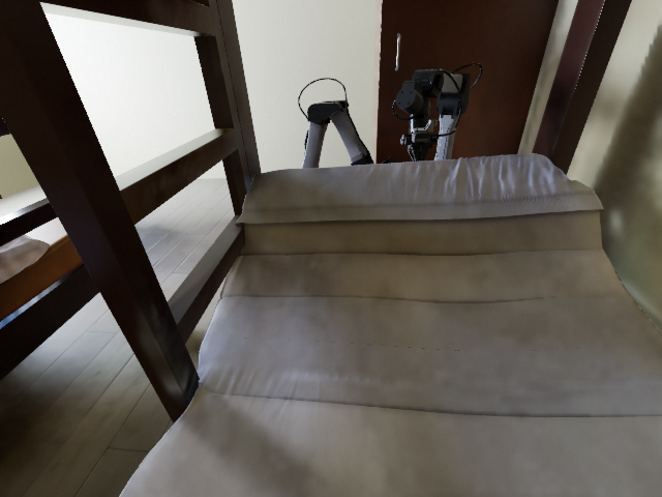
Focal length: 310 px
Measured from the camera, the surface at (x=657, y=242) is 72.7 cm away.
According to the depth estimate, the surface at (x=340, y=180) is 87.0 cm from the camera.
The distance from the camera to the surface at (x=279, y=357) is 65.6 cm.
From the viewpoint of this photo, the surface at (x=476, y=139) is 138.0 cm away.
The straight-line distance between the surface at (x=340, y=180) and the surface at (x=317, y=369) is 50.6 cm.
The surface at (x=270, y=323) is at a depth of 72.6 cm.
